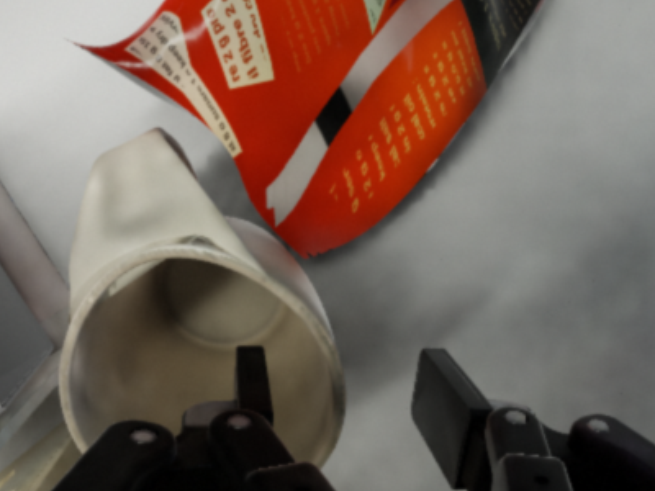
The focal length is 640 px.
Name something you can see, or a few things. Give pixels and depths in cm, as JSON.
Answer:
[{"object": "snack bag", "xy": [279, 41], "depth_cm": 17.2}]

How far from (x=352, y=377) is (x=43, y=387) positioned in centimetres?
13.0

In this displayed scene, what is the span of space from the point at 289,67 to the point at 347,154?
0.04 meters

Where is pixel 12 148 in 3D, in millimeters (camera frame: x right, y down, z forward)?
(-133, -43, 248)

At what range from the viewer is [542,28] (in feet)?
0.80

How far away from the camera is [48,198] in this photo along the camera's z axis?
253mm

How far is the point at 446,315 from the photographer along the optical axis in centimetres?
26.9

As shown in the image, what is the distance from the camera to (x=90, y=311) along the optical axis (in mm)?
165

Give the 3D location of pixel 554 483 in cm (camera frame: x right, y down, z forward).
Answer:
(4.0, 3.9, 10.0)

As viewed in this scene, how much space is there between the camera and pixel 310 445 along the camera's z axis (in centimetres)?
17.7

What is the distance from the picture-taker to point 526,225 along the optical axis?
0.856 feet

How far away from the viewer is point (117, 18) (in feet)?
0.78

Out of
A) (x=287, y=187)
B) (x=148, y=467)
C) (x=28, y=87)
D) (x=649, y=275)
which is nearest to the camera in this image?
(x=148, y=467)

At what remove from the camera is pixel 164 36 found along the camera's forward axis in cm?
17.1

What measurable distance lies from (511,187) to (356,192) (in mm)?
82

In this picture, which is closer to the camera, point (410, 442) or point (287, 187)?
point (287, 187)

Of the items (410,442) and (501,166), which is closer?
(501,166)

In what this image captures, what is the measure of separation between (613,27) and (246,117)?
0.17 meters
